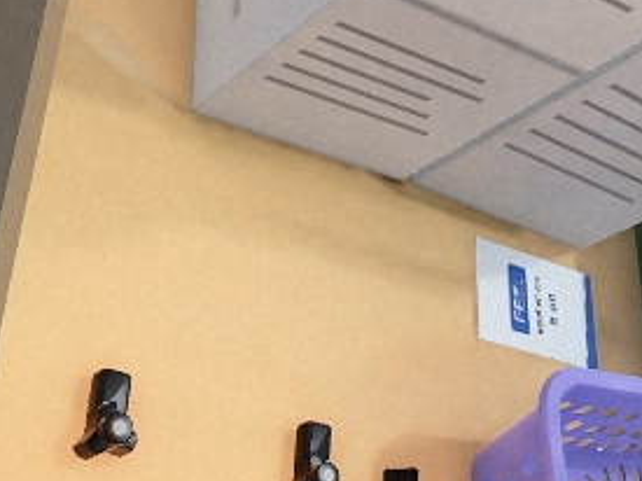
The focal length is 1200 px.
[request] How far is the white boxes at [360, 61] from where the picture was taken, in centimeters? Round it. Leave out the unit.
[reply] 45
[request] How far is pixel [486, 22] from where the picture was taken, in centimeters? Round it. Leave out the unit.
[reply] 42
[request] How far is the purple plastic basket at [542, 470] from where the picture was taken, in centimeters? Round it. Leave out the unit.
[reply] 46
